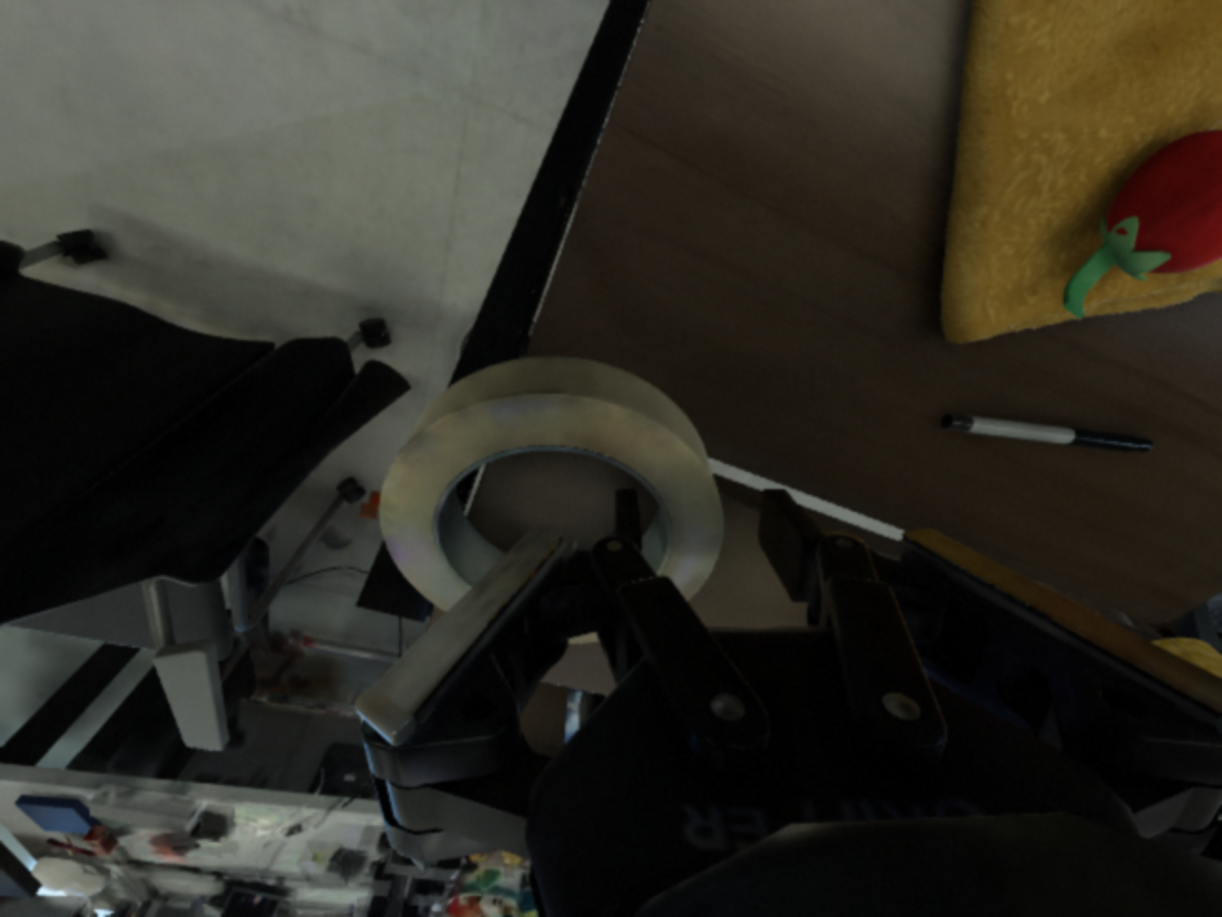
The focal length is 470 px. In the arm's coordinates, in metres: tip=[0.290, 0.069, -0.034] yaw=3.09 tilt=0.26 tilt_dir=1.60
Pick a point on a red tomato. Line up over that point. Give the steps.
Red tomato: pixel (1186, 172)
Spot straight below the gripper: (693, 494)
Offset right in the image ~ 0.196 m
Offset up in the image ~ 0.097 m
Image right, in the arm's axes = (cos(yaw), sin(yaw)) = (cos(3.09), sin(3.09)) = (-0.999, 0.052)
Image up, in the arm's axes = (-sin(yaw), cos(yaw)) = (-0.052, -0.999)
Move = offset right * image right + offset up * image up = 0.196 * (-0.999, 0.052) + 0.097 * (-0.052, -0.999) = (-0.201, -0.087) m
Target = tip + move = (0.290, 0.069) + (-0.201, -0.087) = (0.089, -0.018) m
Distance to move = sqrt((-0.201)**2 + (-0.087)**2) = 0.219 m
Lined up before the move (within 0.02 m)? 0.219 >= 0.02, so no
